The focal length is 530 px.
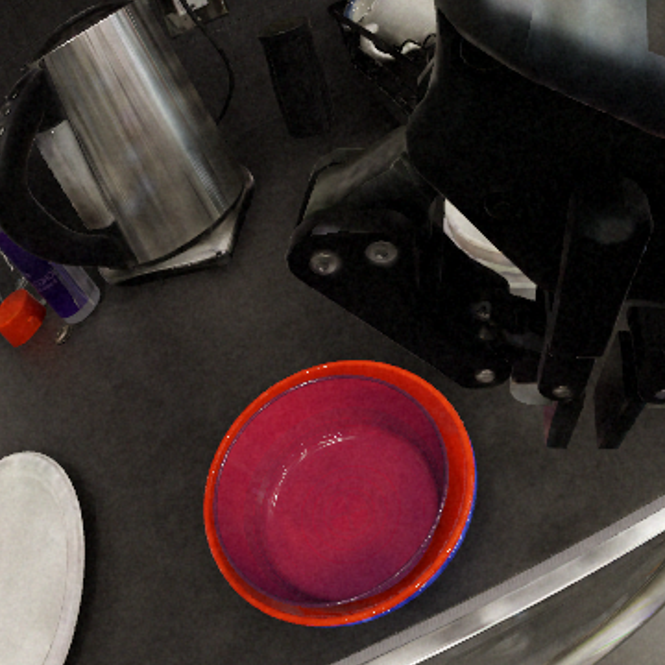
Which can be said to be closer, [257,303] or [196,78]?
[257,303]

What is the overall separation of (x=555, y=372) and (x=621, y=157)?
0.184 ft

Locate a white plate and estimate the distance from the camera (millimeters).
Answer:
(28, 521), 370 millimeters

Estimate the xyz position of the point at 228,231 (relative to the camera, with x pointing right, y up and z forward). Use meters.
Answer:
(-0.098, 0.094, 0.482)

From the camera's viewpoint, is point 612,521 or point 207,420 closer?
point 612,521

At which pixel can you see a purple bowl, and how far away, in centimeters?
(279, 514), 28.7 centimeters

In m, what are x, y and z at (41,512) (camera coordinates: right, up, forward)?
(-0.242, -0.122, 0.370)

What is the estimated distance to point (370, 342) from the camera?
362 mm

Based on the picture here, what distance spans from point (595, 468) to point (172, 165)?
40.1 centimetres

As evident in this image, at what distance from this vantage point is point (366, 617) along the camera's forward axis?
20.0 cm

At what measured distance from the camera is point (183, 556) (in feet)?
0.999

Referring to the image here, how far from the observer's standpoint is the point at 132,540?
0.325 metres

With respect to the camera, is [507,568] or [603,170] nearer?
[603,170]

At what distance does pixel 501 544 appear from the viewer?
24.8cm

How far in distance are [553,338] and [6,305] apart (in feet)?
1.964

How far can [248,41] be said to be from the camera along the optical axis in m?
0.574

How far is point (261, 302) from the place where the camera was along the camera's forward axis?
42.4 cm

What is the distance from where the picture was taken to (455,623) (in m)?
0.266

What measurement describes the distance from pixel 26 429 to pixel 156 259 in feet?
0.629
